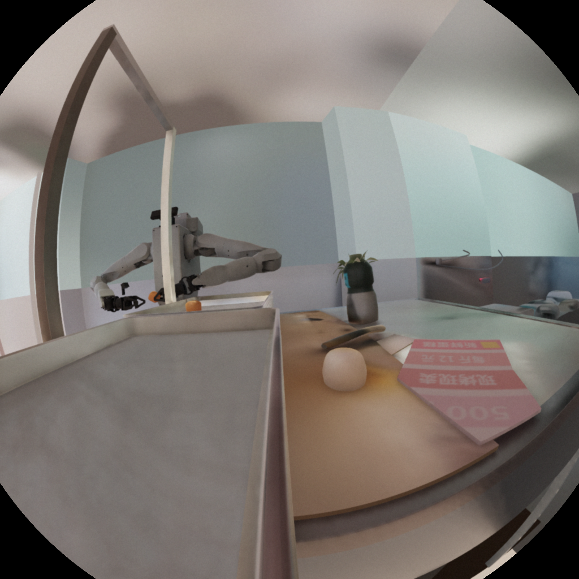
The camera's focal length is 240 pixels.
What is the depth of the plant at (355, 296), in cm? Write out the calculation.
Actual size ≈ 24.0 cm
Opposite edges: (355, 254), (355, 324)
Size in pixels = 324 − 254 = 70 px
Distance = focal length × actual size / size in pixels = 240 × 24.0 / 70 = 82.3 cm
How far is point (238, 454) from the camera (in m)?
0.132
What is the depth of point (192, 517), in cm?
7.5
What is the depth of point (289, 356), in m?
0.517
